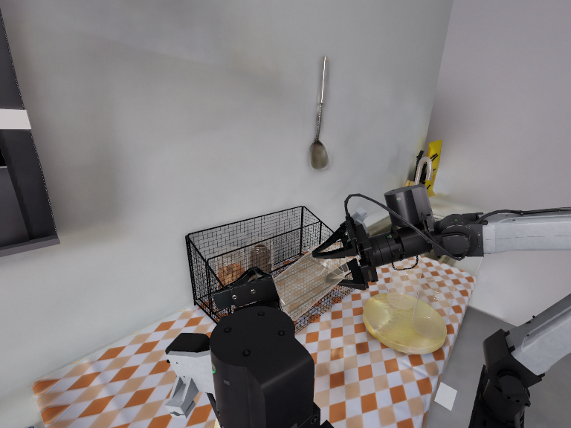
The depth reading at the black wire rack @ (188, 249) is 717 mm.
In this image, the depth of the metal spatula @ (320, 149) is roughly 1003 mm.
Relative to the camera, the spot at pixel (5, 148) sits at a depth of 409 mm.
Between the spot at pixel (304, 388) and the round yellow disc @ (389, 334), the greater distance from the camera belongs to the round yellow disc @ (389, 334).
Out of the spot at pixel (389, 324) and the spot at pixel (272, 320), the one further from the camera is the spot at pixel (389, 324).
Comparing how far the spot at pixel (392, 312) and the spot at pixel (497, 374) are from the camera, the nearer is the spot at pixel (497, 374).
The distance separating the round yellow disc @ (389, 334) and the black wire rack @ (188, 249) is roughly 553 mm.
